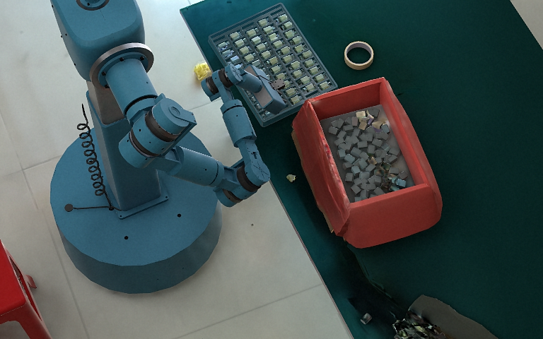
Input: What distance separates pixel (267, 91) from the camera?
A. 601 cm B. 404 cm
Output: B.
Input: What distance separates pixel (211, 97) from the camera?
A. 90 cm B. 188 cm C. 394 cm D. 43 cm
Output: C.
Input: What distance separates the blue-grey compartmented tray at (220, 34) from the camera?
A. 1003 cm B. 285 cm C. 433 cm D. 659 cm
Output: C.
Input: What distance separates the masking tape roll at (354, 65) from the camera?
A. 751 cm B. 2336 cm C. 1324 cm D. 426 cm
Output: D.
